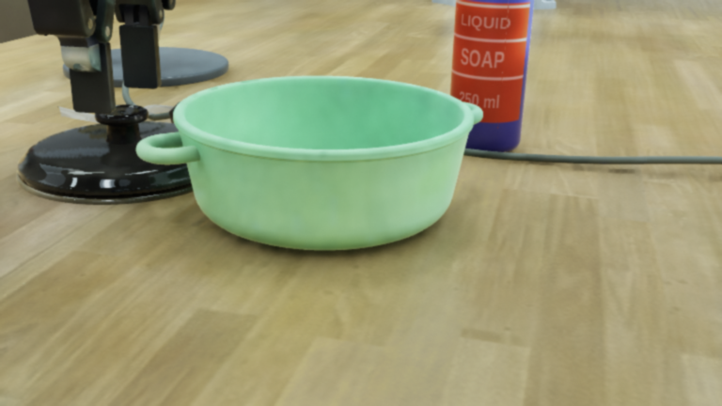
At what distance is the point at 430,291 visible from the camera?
0.349m

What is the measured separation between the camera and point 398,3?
1.233 m

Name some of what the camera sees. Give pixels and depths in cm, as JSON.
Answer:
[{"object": "green dish", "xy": [274, 133], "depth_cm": 48.7}]

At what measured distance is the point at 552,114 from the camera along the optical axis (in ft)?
2.081

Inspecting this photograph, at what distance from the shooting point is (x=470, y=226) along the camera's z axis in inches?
16.47

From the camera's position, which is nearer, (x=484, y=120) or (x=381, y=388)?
(x=381, y=388)

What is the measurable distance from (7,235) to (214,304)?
0.425 ft

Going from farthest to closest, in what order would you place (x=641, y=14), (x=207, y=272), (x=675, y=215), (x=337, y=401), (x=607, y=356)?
(x=641, y=14)
(x=675, y=215)
(x=207, y=272)
(x=607, y=356)
(x=337, y=401)

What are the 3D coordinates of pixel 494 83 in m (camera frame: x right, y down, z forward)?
(0.085, -0.076, 0.514)

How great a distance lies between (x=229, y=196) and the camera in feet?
1.234

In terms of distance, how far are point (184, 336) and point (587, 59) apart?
65.0 cm

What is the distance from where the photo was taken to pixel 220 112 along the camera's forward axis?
18.02 inches

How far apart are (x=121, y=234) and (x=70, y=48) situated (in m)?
0.101

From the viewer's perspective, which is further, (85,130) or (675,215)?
(85,130)

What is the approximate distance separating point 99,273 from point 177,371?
9.1cm

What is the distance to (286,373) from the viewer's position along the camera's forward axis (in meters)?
0.288

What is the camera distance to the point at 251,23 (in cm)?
101.6

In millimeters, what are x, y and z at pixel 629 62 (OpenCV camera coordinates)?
(279, -146, 838)
